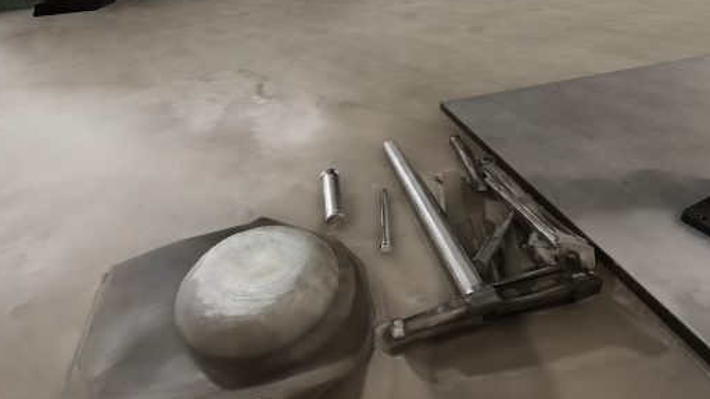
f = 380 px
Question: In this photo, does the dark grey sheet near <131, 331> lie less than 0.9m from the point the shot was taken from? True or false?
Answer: True.

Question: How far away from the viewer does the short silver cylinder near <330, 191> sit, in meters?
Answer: Roughly 0.535m.

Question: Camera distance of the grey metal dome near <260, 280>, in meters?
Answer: Roughly 0.373m.

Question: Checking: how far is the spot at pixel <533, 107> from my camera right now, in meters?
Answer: Roughly 0.688m.

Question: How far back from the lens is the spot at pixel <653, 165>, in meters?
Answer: Roughly 0.499m.

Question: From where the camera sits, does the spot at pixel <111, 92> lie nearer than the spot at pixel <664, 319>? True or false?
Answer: False.

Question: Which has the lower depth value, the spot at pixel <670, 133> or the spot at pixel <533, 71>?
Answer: The spot at pixel <670, 133>.

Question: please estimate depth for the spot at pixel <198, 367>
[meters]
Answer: Roughly 0.346m.

